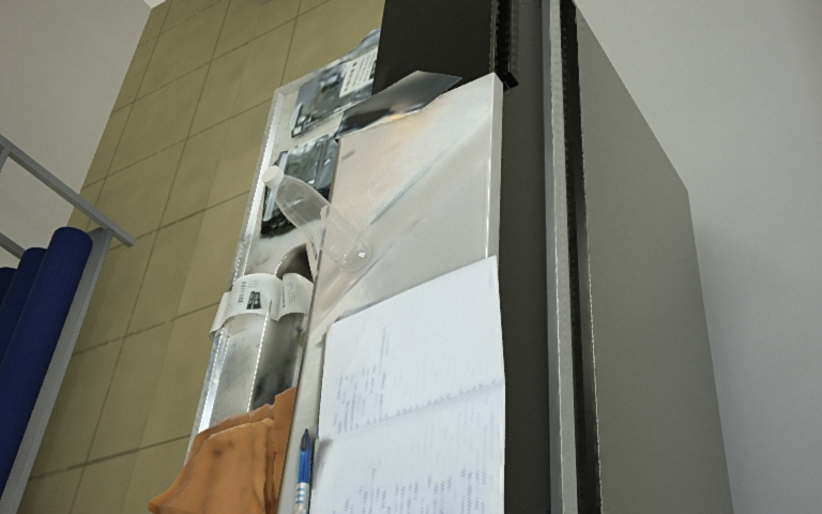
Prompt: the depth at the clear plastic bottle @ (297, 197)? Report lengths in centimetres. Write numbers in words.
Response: One hundred thirty-six centimetres

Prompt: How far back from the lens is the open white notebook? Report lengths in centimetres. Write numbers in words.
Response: One hundred twenty-one centimetres

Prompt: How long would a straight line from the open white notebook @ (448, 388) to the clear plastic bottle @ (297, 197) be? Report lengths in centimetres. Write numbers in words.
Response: Thirty-six centimetres

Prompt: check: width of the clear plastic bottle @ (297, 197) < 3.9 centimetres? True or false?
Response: False

